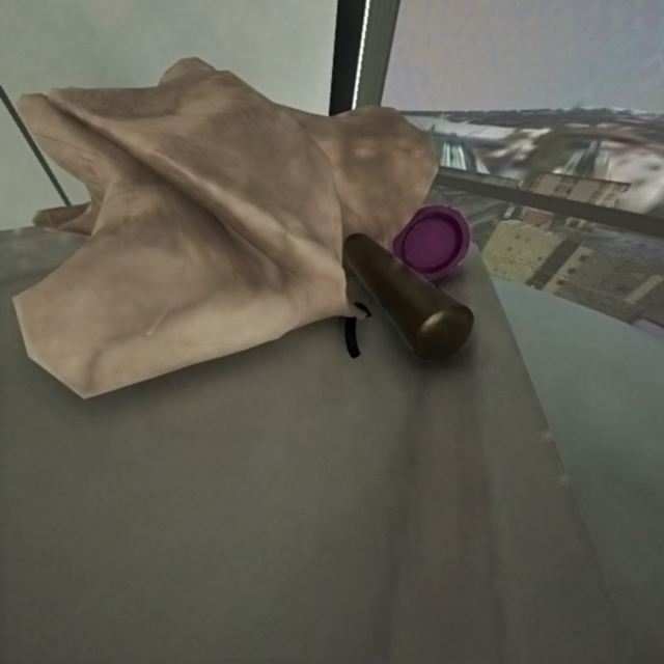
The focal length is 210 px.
Compute the depth of the beige cloth at column 184, row 198 in camera coordinates.
[A] 2.8 centimeters [B] 12.8 centimeters [C] 27.2 centimeters [D] 6.0 centimeters
[D] 6.0 centimeters
How far is the spot at pixel column 274, row 118 from me, looking through this camera?
[A] 11.2 centimeters [B] 2.5 centimeters [C] 5.3 centimeters
[C] 5.3 centimeters
Out of the spot at pixel column 459, row 258 and the spot at pixel column 349, row 50, which is closer in?
[A] the spot at pixel column 459, row 258 [B] the spot at pixel column 349, row 50
[A] the spot at pixel column 459, row 258
how much deeper in the frame is the spot at pixel column 472, row 274 than the spot at pixel column 256, row 445
[A] 13.6 centimeters [B] 8.7 centimeters [C] 21.3 centimeters
[B] 8.7 centimeters
